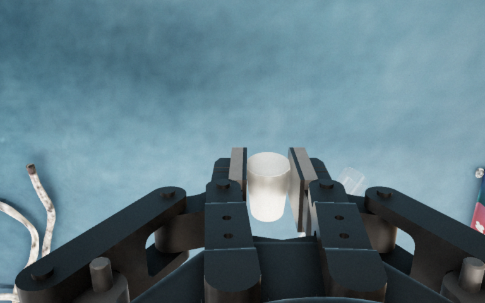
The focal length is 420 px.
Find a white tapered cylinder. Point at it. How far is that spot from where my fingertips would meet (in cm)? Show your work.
Where the fingertips would meet: at (267, 173), depth ≈ 18.3 cm
White tapered cylinder: at (264, 171), depth ≈ 17.7 cm
Ahead = object depth - fingertip depth = 17.7 - 18.3 = -0.6 cm
Right of the fingertips ≈ -0.2 cm
Down from the fingertips ≈ -0.1 cm
Distance = sqrt(ahead^2 + right^2 + down^2) = sqrt((-0.6)^2 + (-0.2)^2 + (-0.1)^2) = 0.6 cm
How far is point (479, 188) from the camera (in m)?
0.304
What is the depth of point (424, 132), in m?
0.280
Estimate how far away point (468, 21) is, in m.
0.241
